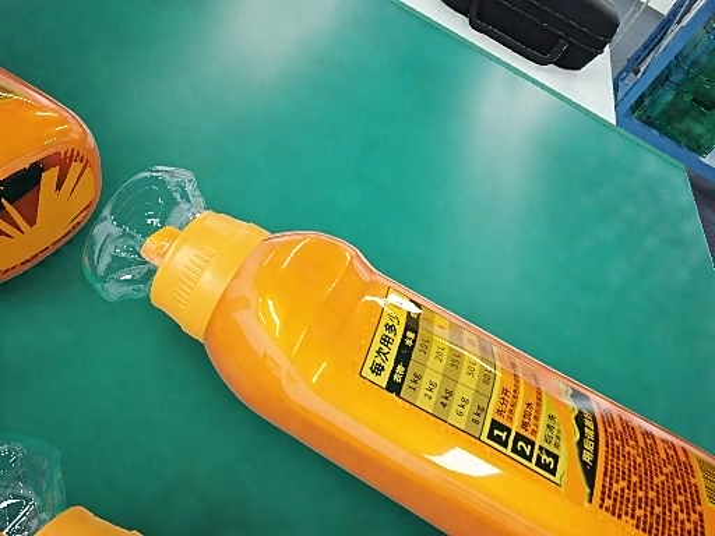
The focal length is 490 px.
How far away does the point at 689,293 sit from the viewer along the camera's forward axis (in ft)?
1.424

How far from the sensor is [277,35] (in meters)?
0.452

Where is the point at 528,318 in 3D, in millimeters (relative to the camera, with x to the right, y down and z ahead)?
(115, 34, 332)

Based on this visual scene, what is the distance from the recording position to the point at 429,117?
0.461 m

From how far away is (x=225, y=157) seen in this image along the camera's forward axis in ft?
1.055

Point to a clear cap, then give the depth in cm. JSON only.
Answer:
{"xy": [169, 191], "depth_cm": 19.9}

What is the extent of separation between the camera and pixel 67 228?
0.223 m

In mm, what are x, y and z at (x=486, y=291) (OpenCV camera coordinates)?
(87, 16, 334)

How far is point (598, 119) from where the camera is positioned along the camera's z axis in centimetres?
62.7

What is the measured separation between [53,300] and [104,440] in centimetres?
7.0

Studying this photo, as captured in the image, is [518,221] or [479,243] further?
[518,221]

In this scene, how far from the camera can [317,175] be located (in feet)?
1.133

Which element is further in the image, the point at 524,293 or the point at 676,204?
the point at 676,204

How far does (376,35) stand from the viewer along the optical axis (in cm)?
53.6

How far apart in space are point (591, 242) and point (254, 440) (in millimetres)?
341

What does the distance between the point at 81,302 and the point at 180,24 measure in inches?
11.02

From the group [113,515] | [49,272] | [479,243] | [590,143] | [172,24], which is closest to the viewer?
[113,515]

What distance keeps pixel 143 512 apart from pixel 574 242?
37.0 centimetres
